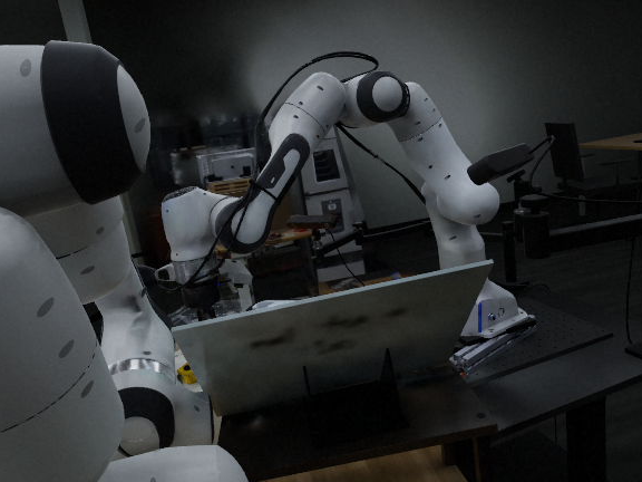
Is it point <302, 92> or the whiteboard at pixel <317, 329> that's farther from the camera? Tell me briefly.
Point <302, 92> is the farther one.

When you look at this photo, can you tell me which of the two, point <65, 52> or the dark brown stand at pixel <259, 450>, is positioned farther away from the camera that took it? Tell me briefly.
The dark brown stand at pixel <259, 450>, I'd say.

Which has the lower depth value, point <247, 374> or point <575, 378>? Tell me briefly.
point <247, 374>

Let me check the distance from the dark brown stand at pixel <259, 450> to point <363, 109>. Answer in cm. Tell me briefly.
Close to 66.3 cm.

Which of the two, point <252, 362> or point <363, 109>, is further from the camera? Tell me briefly.
Point <363, 109> is farther.

I need to know if point <58, 188> is closer than 13 cm to the camera. (yes/no)
no

Checking: how far is the whiteboard at pixel <317, 329> from point <252, 362>, in cm? Tell me briefly.
Just about 10.5 cm.

Estimate the distance that separates point <65, 52> and point <575, 378>. Answer in cm. Tell me briefly.
Around 115.0 cm, point to point.

